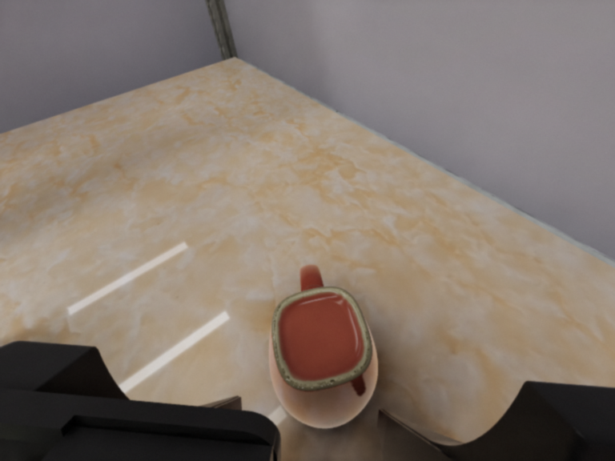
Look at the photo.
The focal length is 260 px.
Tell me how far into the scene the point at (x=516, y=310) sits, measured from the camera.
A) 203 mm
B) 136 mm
A) 203 mm
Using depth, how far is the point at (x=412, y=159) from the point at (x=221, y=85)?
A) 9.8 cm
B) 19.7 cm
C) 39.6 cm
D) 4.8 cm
C) 39.6 cm
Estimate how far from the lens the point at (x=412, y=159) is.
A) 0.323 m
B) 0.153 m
A) 0.323 m
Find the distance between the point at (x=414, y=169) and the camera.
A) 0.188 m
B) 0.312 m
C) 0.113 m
B) 0.312 m
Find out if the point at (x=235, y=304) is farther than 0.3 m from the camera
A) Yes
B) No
B) No
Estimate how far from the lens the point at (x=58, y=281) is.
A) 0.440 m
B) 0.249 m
B) 0.249 m
